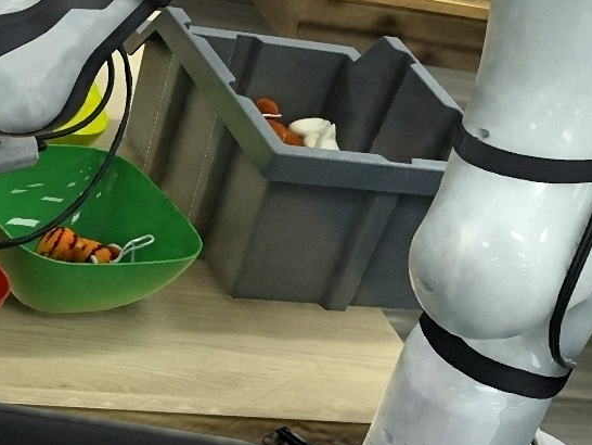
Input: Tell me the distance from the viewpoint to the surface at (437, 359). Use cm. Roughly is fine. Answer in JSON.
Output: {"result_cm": 156}
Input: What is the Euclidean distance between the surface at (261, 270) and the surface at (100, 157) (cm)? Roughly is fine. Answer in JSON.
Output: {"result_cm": 18}
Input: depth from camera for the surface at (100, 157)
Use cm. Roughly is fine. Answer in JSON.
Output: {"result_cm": 208}
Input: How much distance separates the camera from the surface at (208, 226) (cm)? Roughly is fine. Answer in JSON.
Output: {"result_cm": 213}
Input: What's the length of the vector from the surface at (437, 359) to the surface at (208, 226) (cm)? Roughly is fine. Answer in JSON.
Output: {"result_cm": 61}
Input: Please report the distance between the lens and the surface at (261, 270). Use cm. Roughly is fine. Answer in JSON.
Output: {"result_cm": 208}
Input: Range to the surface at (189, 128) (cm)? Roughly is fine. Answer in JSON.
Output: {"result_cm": 218}
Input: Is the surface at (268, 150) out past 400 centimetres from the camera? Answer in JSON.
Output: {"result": false}
